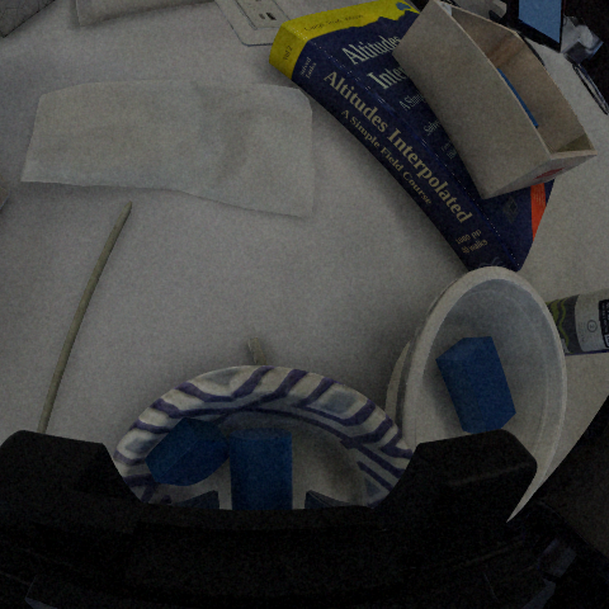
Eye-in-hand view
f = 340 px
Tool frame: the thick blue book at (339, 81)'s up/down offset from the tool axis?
In gripper coordinates, the vertical delta from the gripper's pointing axis to the thick blue book at (339, 81) is 0.214 meters up.

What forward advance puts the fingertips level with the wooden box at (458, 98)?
The forward offset of the wooden box at (458, 98) from the gripper's fingertips along the tool axis is 0.092 meters.

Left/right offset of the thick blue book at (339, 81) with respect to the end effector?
To line the gripper up with the thick blue book at (339, 81), it needs to move 0.052 meters right.

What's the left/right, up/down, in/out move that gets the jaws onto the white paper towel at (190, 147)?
My fingers reach the white paper towel at (190, 147) once I move 0.042 meters left, 0.160 meters up and 0.095 meters forward.

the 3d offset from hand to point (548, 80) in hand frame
For the tool tip to get to point (548, 80), move it 0.244 meters right, 0.260 meters up and 0.111 meters forward.

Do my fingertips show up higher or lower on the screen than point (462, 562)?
In the 2D image, the fingertips appear higher than point (462, 562).

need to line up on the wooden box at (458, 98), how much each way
In the wrist camera view, aligning the jaws with the wooden box at (458, 98) takes a move of 0.127 meters right and 0.206 meters up.

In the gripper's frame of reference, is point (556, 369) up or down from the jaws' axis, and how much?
Seen from the wrist camera, point (556, 369) sits off the gripper axis vertically, at 0.037 meters up.

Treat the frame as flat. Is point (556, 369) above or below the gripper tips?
Point (556, 369) appears above the gripper tips in the frame.

